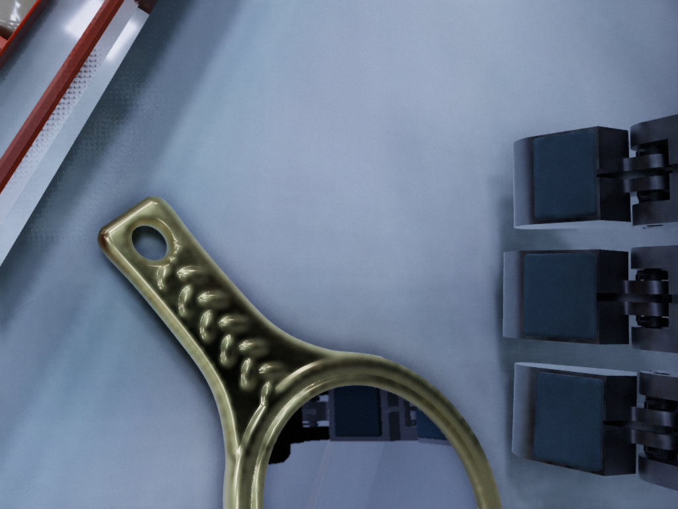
Prompt: please estimate depth for the surface at (469, 181)
In meters, please.
Response: 0.166 metres

Prompt: Quick one: depth of the surface at (510, 474)? In meters, please.
Response: 0.154 metres

Prompt: For the surface at (575, 494) and the surface at (195, 79), which is farther from the camera?
Response: the surface at (575, 494)

